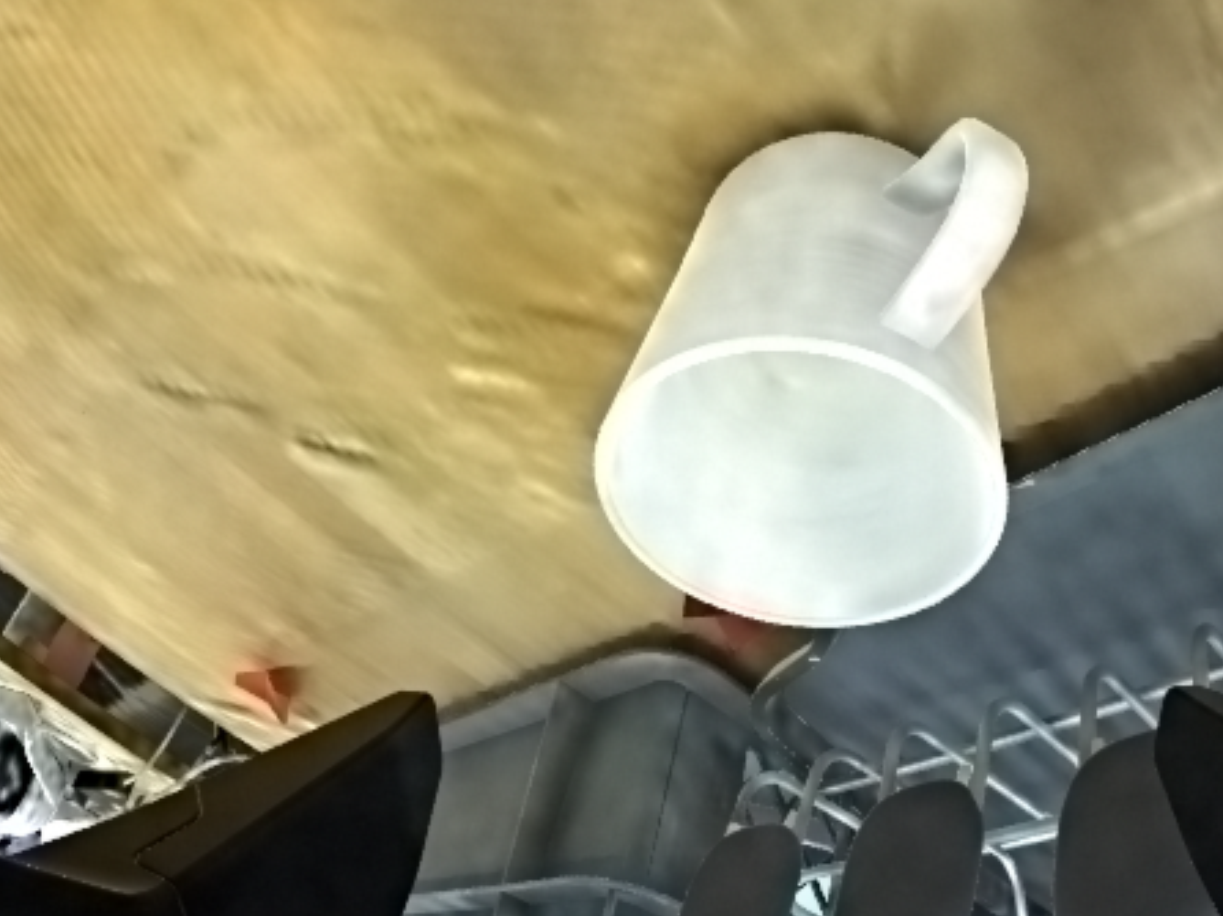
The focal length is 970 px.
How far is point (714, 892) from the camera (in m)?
0.261
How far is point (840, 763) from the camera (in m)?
0.359
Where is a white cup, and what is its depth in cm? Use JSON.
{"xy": [788, 311], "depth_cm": 14.7}
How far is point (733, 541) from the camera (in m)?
0.201
